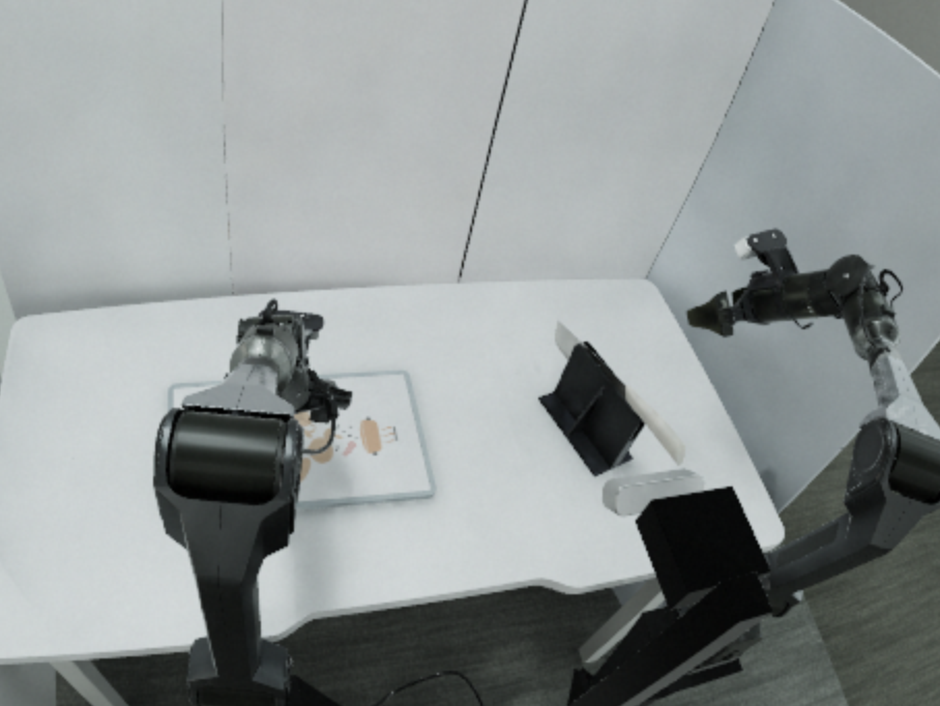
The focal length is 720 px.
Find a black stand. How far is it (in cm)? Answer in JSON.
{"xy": [584, 402], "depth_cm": 106.4}
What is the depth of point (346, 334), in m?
1.15
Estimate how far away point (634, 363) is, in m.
1.21
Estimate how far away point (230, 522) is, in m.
0.46
